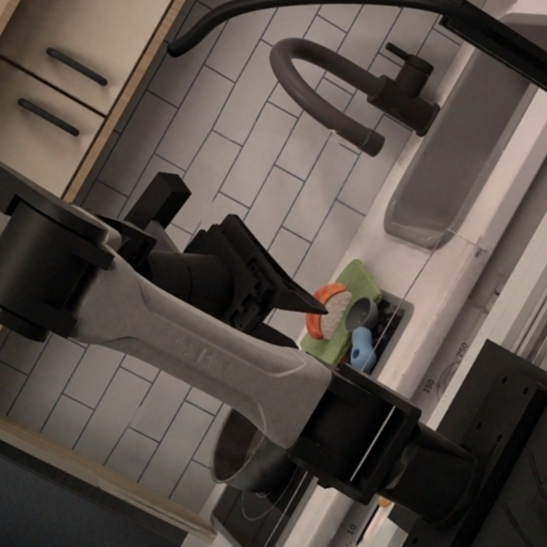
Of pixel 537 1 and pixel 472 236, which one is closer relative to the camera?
pixel 472 236

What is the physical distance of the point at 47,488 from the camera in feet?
8.22

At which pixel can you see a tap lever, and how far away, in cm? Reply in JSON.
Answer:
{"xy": [409, 60], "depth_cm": 194.9}

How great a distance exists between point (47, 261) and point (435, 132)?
704 millimetres

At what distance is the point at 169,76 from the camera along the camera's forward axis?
1916 millimetres

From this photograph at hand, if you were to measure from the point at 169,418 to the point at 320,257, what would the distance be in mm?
222

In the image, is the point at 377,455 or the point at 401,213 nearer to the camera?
the point at 377,455

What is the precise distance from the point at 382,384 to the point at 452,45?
0.63m

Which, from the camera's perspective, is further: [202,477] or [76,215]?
[202,477]

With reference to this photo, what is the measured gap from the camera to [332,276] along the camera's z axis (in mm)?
1994

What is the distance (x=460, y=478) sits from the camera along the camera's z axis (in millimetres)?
1442

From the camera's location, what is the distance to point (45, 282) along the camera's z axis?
4.344 ft

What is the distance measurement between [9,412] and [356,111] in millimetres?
457

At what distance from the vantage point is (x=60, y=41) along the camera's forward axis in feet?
5.96

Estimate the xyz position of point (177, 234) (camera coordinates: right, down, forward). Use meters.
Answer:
(-0.095, -0.039, 1.942)

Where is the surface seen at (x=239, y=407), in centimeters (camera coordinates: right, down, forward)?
(-2.4, 9.6, 140.4)

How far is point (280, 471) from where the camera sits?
181.5 cm

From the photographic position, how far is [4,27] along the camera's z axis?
175.5 cm

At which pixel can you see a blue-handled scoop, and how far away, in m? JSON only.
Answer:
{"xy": [356, 325], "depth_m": 1.833}
